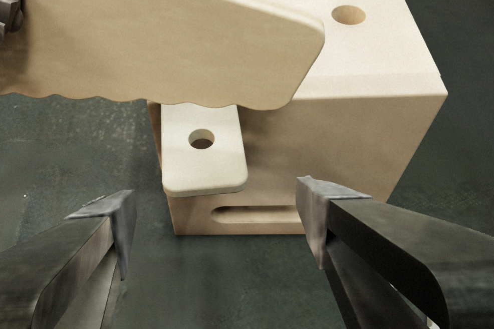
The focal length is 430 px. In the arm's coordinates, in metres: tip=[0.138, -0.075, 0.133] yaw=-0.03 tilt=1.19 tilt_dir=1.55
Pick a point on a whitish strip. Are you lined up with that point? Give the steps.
Whitish strip: pixel (214, 125)
Where the gripper would land if lowered vertically: (220, 313)
Error right in the picture ~ 0.002 m
Error up in the picture ~ 0.030 m
Picture right, in the arm's axes = (cos(yaw), sin(yaw)) = (cos(-0.03), sin(-0.03)) = (1.000, -0.030)
Picture up, in the arm's axes = (-sin(yaw), cos(yaw)) = (0.030, 1.000)
Move = error right * picture right + error up * picture up = 0.002 * (1.000, -0.030) + 0.030 * (0.030, 1.000) = (0.003, 0.030) m
New position = tip + move = (0.138, -0.075) + (0.003, 0.030) = (0.141, -0.045) m
Length of the move = sqrt(0.003**2 + 0.030**2) = 0.030 m
Lined up (within 0.02 m)? 0.030 >= 0.02, so no
